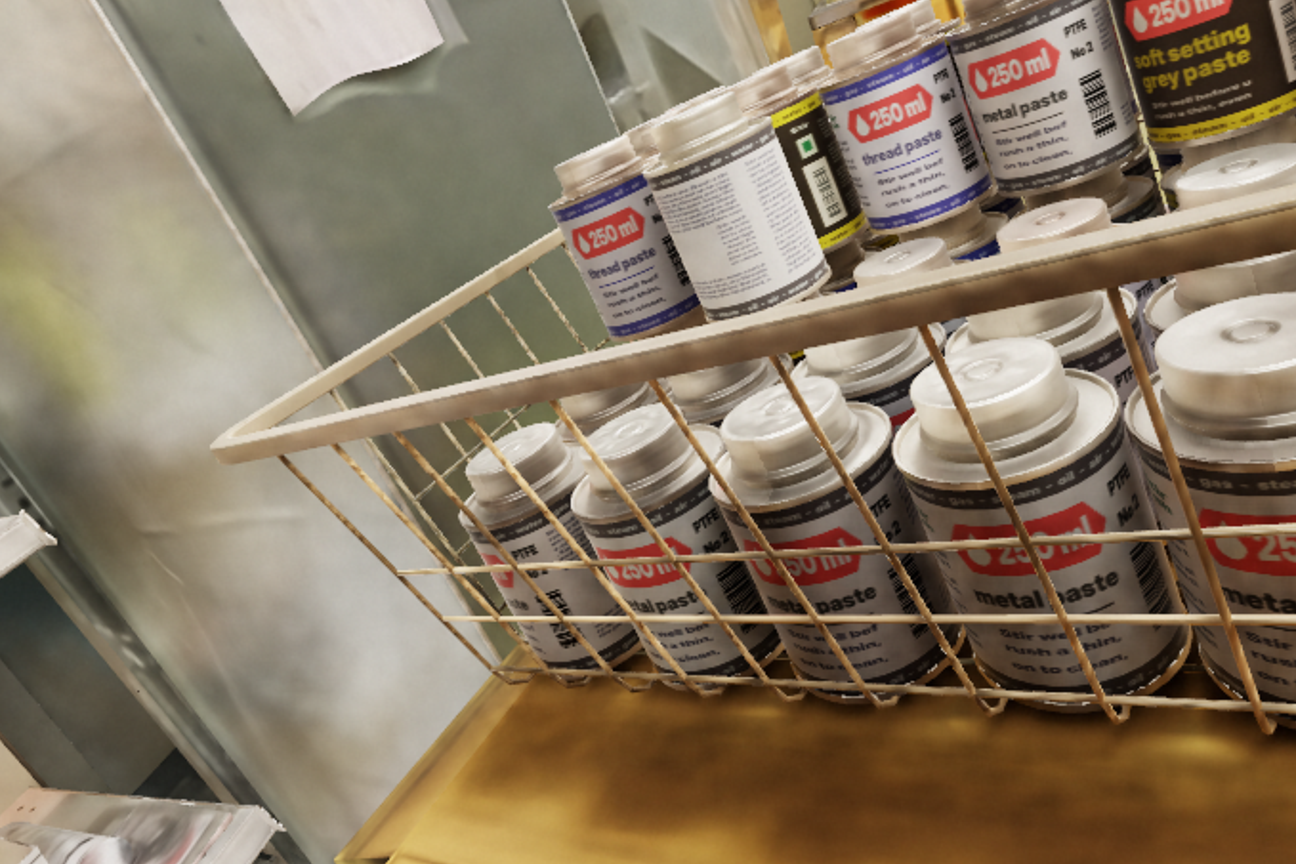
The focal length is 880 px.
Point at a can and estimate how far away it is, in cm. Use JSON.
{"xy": [899, 182], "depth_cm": 42.4}
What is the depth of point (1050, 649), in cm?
24.9
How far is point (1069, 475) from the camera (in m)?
0.232
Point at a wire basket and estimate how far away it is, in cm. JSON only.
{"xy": [1243, 231], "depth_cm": 13.6}
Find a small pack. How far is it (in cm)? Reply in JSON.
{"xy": [168, 849], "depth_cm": 80.9}
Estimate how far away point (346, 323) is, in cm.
56.9
